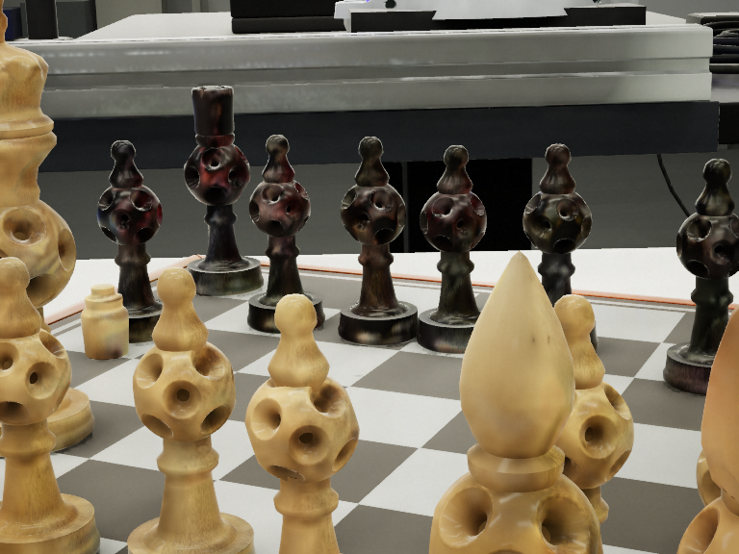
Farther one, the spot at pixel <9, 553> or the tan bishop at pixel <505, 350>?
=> spot at pixel <9, 553>
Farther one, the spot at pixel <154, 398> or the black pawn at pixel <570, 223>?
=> black pawn at pixel <570, 223>
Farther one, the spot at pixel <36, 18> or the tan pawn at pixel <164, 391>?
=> spot at pixel <36, 18>
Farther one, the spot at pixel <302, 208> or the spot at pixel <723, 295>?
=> spot at pixel <302, 208>
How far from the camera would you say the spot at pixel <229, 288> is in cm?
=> 50.6
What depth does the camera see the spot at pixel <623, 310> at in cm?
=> 47.9
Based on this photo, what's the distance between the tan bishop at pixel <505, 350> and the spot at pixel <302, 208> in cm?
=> 28.0
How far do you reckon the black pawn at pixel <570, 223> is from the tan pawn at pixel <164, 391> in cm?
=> 18.8
